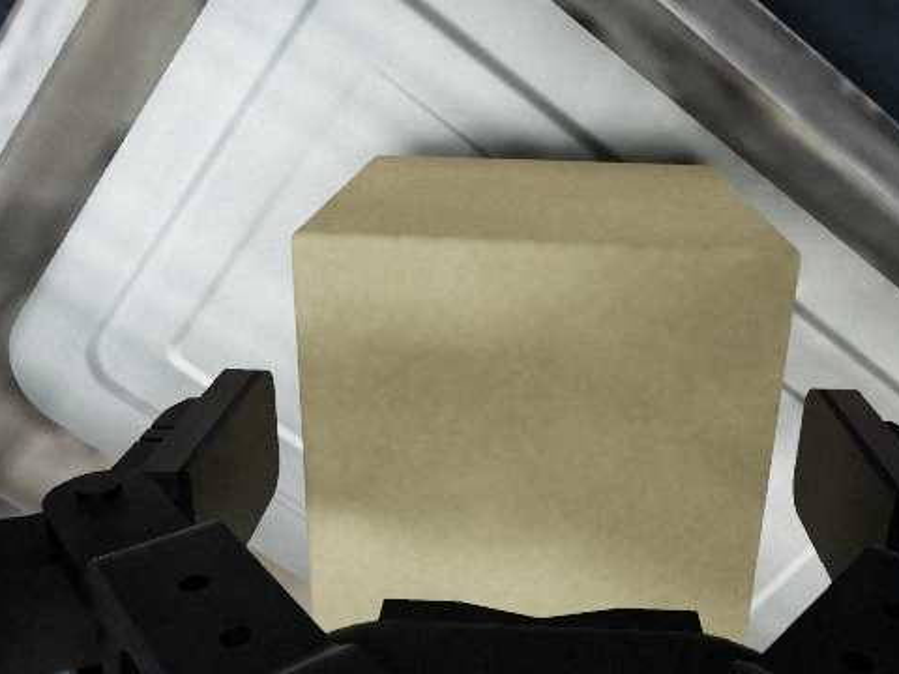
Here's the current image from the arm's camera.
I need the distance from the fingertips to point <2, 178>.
Something like 4.4 inches.

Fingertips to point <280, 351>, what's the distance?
It's 3.0 inches.

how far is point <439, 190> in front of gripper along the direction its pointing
Around 0.5 inches forward.

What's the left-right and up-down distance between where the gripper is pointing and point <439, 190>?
Just 0.7 inches to the left and 1.4 inches up.

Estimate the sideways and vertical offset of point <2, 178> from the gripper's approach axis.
To center point <2, 178> on the tool axis, the gripper moves 4.0 inches to the left and 1.4 inches up.

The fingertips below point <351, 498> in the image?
No.

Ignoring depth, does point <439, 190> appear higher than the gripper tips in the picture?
Yes.

